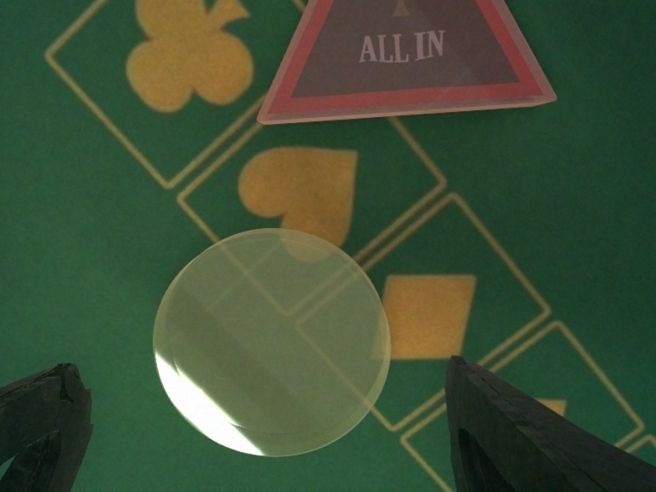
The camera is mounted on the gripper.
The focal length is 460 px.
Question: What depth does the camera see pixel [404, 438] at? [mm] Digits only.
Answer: 130

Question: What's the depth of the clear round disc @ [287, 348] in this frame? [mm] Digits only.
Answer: 114

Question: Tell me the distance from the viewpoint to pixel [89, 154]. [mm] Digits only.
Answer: 115

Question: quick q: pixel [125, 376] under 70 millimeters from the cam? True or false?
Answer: false

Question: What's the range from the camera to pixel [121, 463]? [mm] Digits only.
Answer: 132

